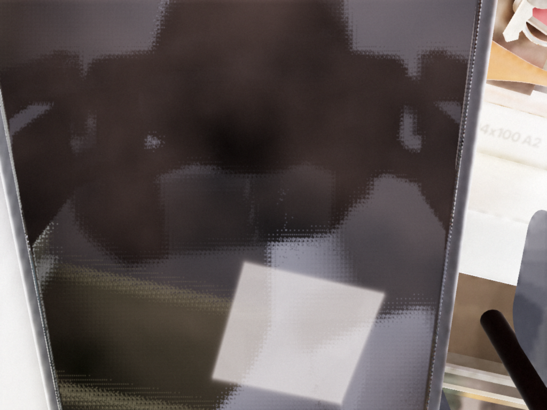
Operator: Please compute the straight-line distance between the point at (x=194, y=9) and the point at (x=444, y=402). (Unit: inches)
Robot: 16.2
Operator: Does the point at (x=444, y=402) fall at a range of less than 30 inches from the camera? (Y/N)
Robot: Y
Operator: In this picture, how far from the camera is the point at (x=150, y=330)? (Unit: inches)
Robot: 4.1
